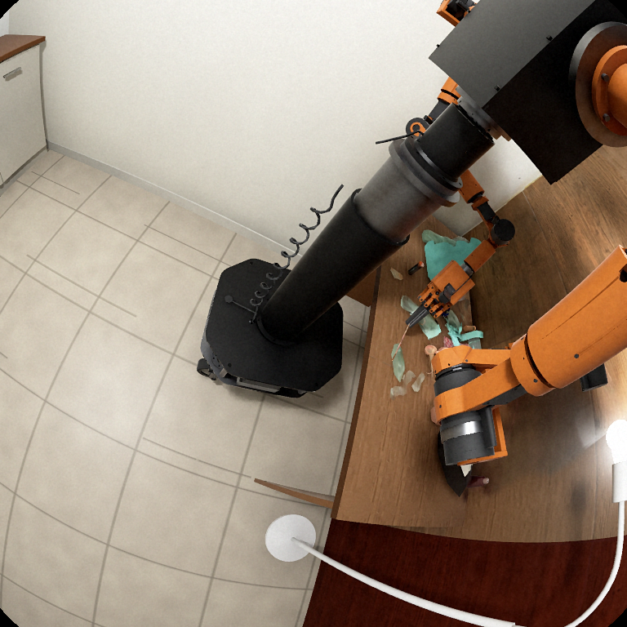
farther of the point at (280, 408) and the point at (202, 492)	the point at (280, 408)
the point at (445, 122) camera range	37 centimeters
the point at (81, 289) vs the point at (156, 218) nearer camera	the point at (81, 289)
